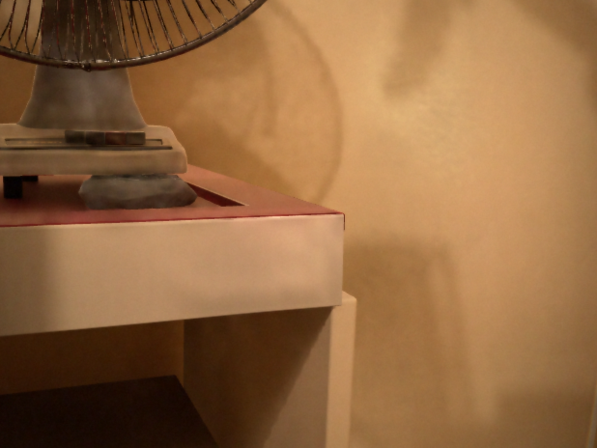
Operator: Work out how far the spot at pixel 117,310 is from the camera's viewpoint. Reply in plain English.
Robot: Looks like 0.458 m.
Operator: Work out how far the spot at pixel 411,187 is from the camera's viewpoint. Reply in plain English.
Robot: Looks like 1.065 m.
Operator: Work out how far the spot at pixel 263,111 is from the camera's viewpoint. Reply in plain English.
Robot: Looks like 0.965 m.
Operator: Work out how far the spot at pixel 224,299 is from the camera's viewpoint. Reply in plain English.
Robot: Looks like 0.485 m.
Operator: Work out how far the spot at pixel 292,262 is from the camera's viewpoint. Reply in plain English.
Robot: Looks like 0.498 m.
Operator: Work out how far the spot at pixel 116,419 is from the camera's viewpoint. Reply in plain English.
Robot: Looks like 0.831 m.
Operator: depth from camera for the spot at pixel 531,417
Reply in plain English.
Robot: About 1.215 m.
